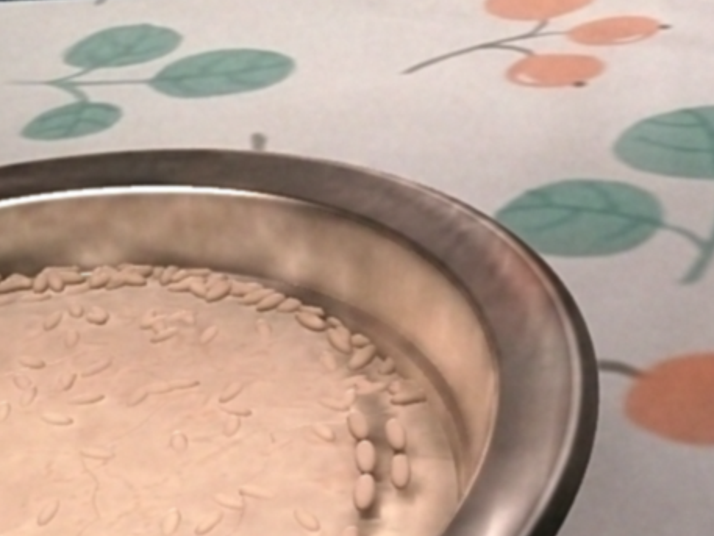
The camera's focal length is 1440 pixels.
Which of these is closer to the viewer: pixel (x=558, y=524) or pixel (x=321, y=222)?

pixel (x=558, y=524)

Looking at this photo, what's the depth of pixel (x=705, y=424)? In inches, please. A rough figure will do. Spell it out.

eight inches

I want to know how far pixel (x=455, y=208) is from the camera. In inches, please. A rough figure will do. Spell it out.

seven inches

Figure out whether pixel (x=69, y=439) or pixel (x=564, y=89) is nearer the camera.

pixel (x=69, y=439)

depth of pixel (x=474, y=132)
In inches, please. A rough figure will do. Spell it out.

twelve inches

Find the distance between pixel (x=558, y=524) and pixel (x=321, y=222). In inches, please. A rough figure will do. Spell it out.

three inches

